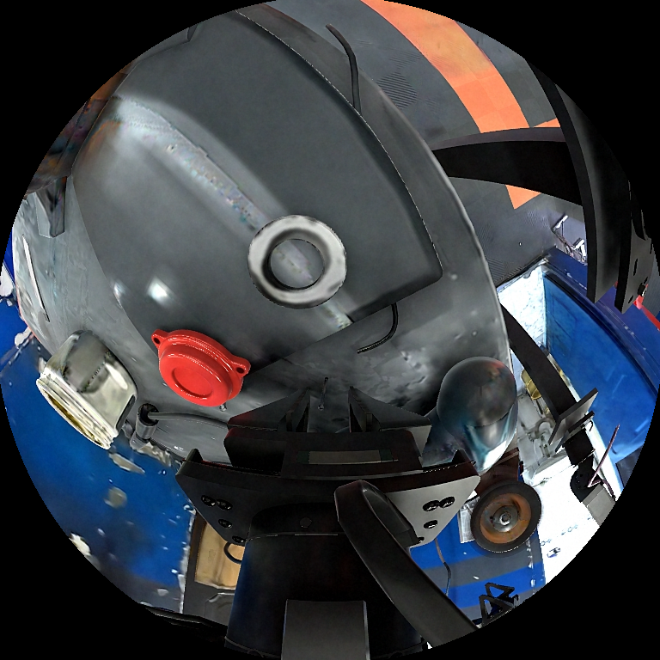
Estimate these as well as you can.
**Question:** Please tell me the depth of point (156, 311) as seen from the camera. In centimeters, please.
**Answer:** The depth of point (156, 311) is 11.1 centimeters.

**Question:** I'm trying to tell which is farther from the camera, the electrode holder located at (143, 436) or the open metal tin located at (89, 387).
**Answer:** Between the open metal tin located at (89, 387) and the electrode holder located at (143, 436), the one that lies farther from the camera is the electrode holder.

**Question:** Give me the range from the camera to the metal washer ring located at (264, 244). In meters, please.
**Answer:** Along the camera's viewing axis, the metal washer ring located at (264, 244) is 0.087 meters out.

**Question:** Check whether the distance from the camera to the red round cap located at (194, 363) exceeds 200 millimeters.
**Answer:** no

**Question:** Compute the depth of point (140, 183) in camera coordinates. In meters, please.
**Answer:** In this image, the depth of point (140, 183) is roughly 0.066 meters.

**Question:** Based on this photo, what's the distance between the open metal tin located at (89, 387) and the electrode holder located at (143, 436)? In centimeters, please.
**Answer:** distance from the open metal tin located at (89, 387) to the electrode holder located at (143, 436) is roughly 13.0 centimeters

